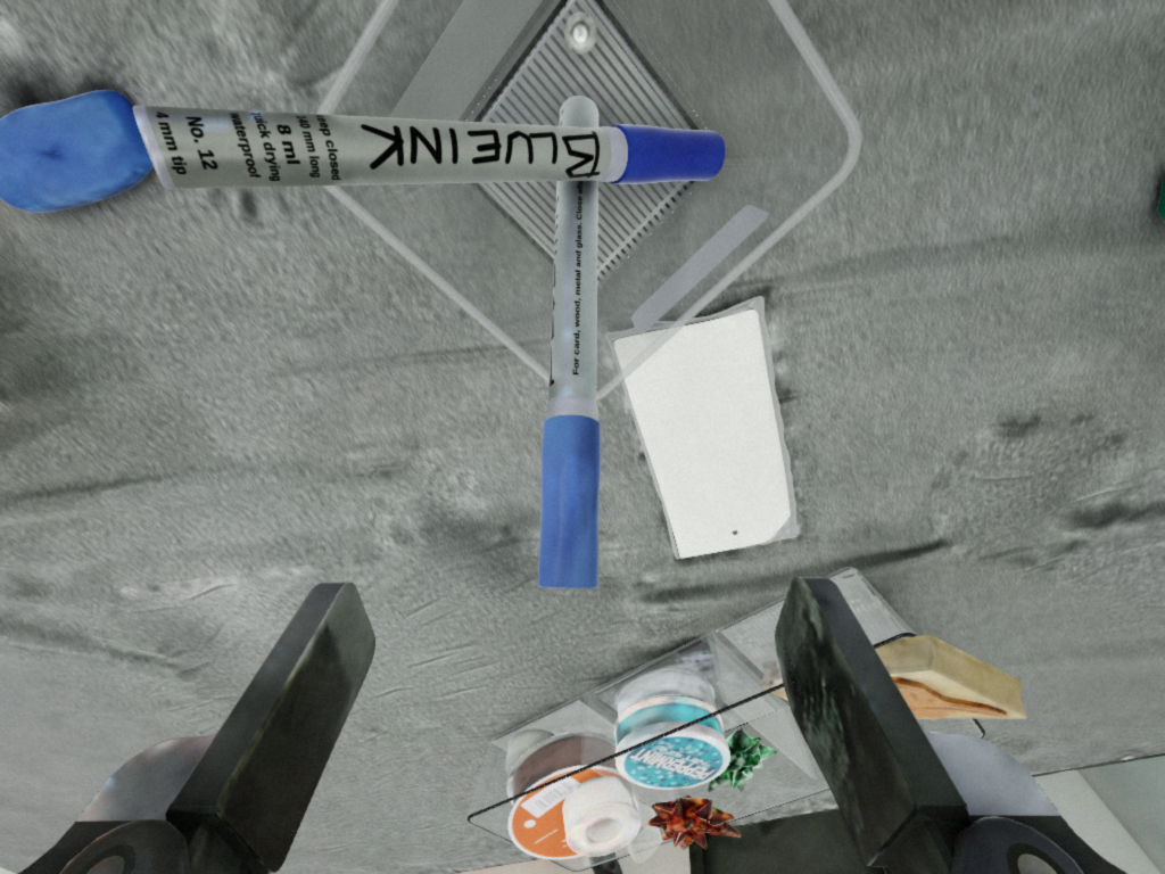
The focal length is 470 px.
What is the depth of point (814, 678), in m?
0.08
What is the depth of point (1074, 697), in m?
0.37
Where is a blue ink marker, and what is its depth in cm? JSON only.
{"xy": [420, 146], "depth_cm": 11.3}
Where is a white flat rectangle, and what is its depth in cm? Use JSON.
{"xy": [715, 437], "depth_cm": 23.6}
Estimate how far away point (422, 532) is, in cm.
28.1
